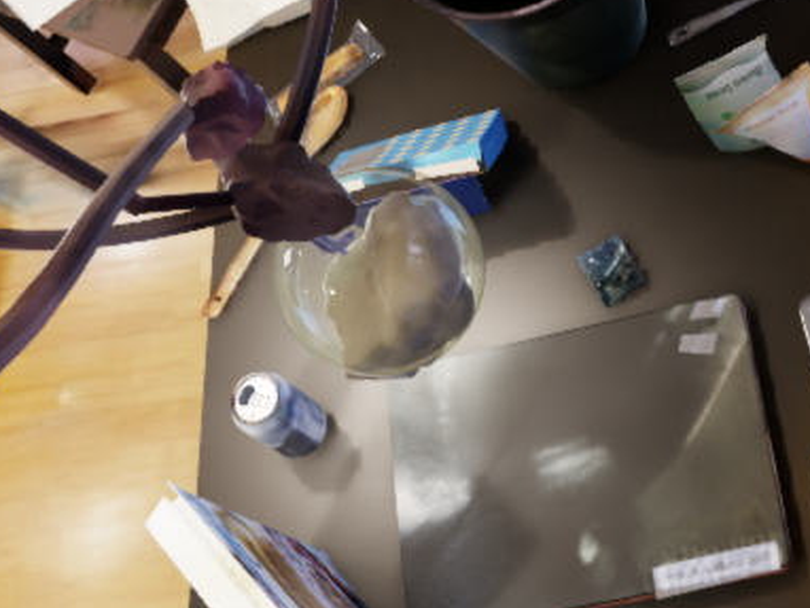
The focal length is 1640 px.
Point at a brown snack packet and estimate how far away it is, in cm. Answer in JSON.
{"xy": [359, 47], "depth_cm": 195.5}
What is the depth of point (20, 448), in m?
2.757
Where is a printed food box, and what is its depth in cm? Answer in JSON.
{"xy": [283, 592], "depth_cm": 143.3}
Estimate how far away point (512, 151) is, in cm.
185.0
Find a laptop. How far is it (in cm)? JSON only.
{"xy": [484, 526], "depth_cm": 163.2}
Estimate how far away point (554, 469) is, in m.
1.638
